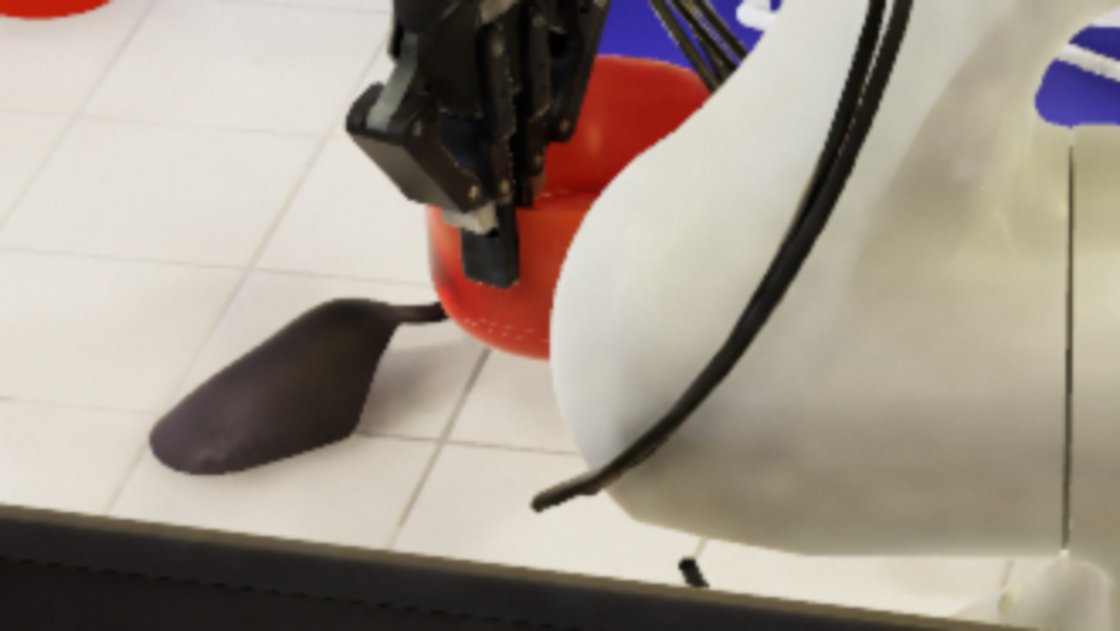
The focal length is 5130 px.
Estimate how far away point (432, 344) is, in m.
1.999
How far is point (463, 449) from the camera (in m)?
1.933
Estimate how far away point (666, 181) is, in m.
1.268
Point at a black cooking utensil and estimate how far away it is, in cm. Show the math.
Pixel: (280, 408)
Opposite edges: (268, 338), (339, 440)
Apparent span = √((339 − 268)² + (440 − 338)²) = 124 px
True span ≈ 4.8 cm
Distance from the camera = focal length × true span ÷ apparent span = 5130 × 4.8 ÷ 124 = 198.6 cm
